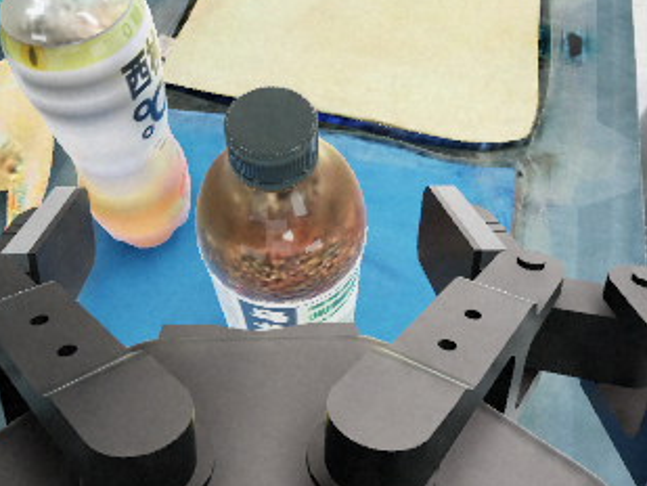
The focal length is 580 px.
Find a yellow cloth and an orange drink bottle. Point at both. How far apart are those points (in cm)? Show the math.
Yellow cloth: at (333, 28), depth ≈ 47.5 cm
Orange drink bottle: at (53, 34), depth ≈ 22.9 cm
Difference in the image plane ≈ 15.2 cm
Depth difference = 47.5 − 22.9 = 24.6 cm
Straight-line distance = √(difference in the image plane² + depth difference²) = √(15.2² + 24.6²) = 28.9 cm
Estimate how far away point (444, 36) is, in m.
0.462
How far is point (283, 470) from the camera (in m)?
0.066
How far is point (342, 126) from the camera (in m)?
0.424
